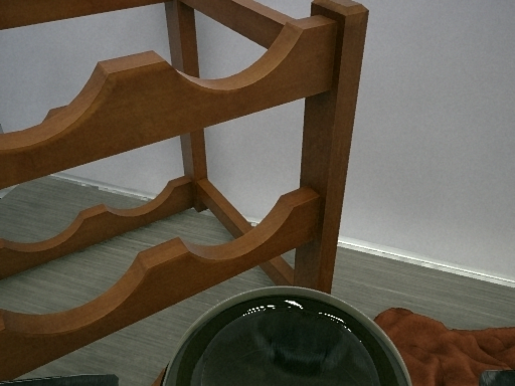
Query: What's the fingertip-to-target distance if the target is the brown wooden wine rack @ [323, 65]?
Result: Around 18.7 cm to the brown wooden wine rack @ [323, 65].
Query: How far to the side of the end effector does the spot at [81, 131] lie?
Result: About 8.0 cm left, I think.
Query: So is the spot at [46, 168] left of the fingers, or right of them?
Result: The answer is left.
